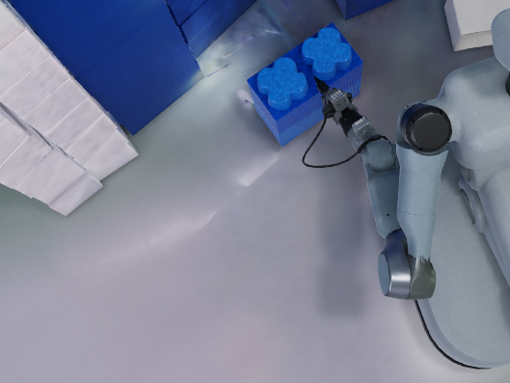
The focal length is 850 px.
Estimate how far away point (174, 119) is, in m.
2.723
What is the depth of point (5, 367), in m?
2.574
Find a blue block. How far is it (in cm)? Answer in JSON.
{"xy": [287, 80], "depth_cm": 233.7}
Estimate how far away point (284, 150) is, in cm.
265.3
